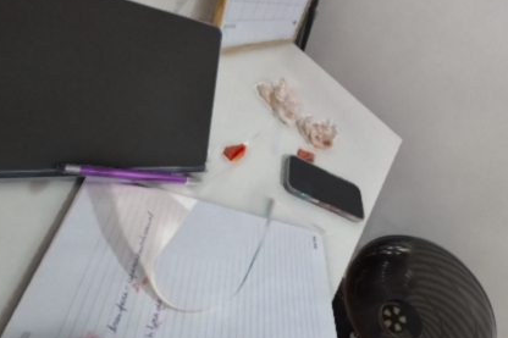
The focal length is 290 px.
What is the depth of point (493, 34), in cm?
76.8
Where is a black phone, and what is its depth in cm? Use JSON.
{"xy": [302, 182], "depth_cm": 44.6}
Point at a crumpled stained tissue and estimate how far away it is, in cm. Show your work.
Pixel: (318, 136)
Edge pixels: (301, 129), (336, 136)
Apparent span = √((336 − 301)² + (136 − 129)²) = 36 px
True span ≈ 7.0 cm
Depth = focal length × true span / apparent span = 290 × 7.0 / 36 = 56.4 cm
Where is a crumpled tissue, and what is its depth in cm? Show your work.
Pixel: (281, 98)
Edge pixels: (265, 81), (297, 119)
Apparent span = √((297 − 265)² + (119 − 81)²) = 50 px
True span ≈ 10.3 cm
Depth = focal length × true span / apparent span = 290 × 10.3 / 50 = 59.7 cm
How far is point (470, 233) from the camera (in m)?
0.983
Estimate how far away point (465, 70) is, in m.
0.826
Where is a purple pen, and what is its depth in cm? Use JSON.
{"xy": [76, 169], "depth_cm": 26.5}
